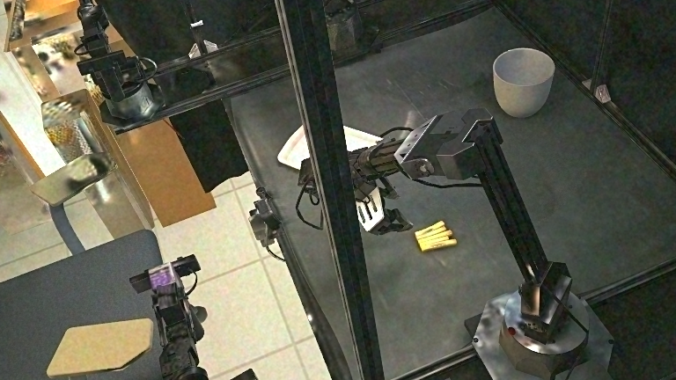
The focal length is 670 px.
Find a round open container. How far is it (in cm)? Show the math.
Pixel: (530, 81)
Endpoints: (524, 48), (524, 117)
Size in the image = 117 - 48 = 69 px
Physical size ≈ 14.7 cm
Depth = focal length × physical size / size in the image = 670 × 14.7 / 69 = 142.7 cm
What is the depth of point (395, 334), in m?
1.150
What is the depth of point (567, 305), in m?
1.023
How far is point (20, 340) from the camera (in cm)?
162.9
